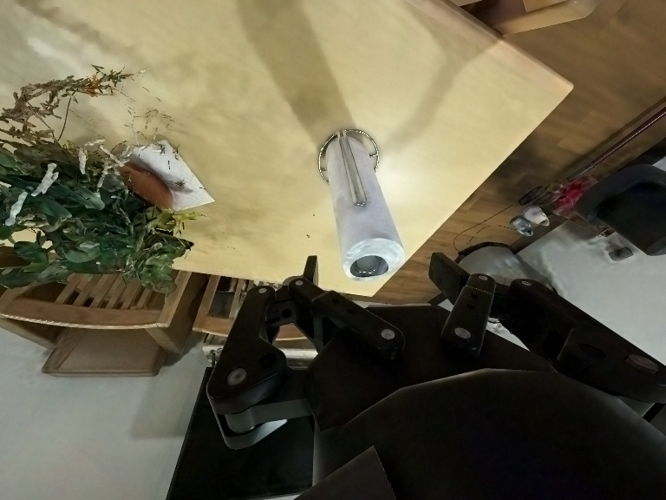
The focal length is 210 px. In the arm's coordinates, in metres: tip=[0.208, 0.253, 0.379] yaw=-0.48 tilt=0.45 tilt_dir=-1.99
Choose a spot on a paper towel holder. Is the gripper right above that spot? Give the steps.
Paper towel holder: pixel (358, 203)
Where the gripper would land: (341, 124)
Gap right in the image ≈ 0.001 m
Gap up in the image ≈ -0.004 m
Image right, in the arm's axes = (cos(yaw), sin(yaw)) = (cos(-0.48), sin(-0.48)) = (0.887, -0.462)
Image up, in the arm's axes = (-sin(yaw), cos(yaw)) = (0.462, 0.887)
Move = gap right × image right + gap up × image up = 0.001 × (0.887, -0.462) + (-0.004) × (0.462, 0.887) = (-0.001, -0.004) m
Goal = tip + move = (0.208, 0.253) + (-0.001, -0.004) = (0.207, 0.249) m
Distance to move = √((-0.001)² + (-0.004)²) = 0.004 m
Lined up (within 0.02 m)? 0.004 < 0.02, so yes
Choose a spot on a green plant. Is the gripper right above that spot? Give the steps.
Green plant: pixel (96, 214)
Where the gripper would land: (341, 124)
Gap right in the image ≈ -0.372 m
Gap up in the image ≈ -0.054 m
Image right, in the arm's axes = (cos(yaw), sin(yaw)) = (cos(-0.48), sin(-0.48)) = (0.887, -0.462)
Image up, in the arm's axes = (-sin(yaw), cos(yaw)) = (0.462, 0.887)
Move = gap right × image right + gap up × image up = -0.372 × (0.887, -0.462) + (-0.054) × (0.462, 0.887) = (-0.355, 0.124) m
Goal = tip + move = (0.208, 0.253) + (-0.355, 0.124) = (-0.147, 0.377) m
Distance to move = √((-0.355)² + 0.124²) = 0.376 m
Lined up (within 0.02 m)? 0.376 ≥ 0.02, so no
